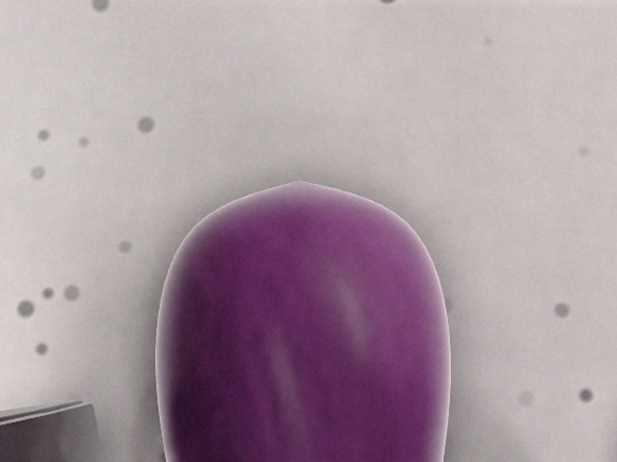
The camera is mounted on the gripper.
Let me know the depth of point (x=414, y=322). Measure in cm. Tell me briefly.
Point (x=414, y=322) has a depth from the camera of 10.5 centimeters.
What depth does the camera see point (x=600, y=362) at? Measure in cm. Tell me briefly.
Point (x=600, y=362) appears at a camera distance of 13.7 centimeters.
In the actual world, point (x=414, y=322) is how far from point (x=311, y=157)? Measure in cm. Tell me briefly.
Measured point to point, point (x=414, y=322) and point (x=311, y=157) are 4.4 centimeters apart.
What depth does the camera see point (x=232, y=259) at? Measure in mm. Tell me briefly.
In camera coordinates, point (x=232, y=259) has a depth of 103 millimeters.
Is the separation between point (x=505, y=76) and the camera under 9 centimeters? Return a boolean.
False
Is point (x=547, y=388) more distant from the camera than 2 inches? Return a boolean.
True
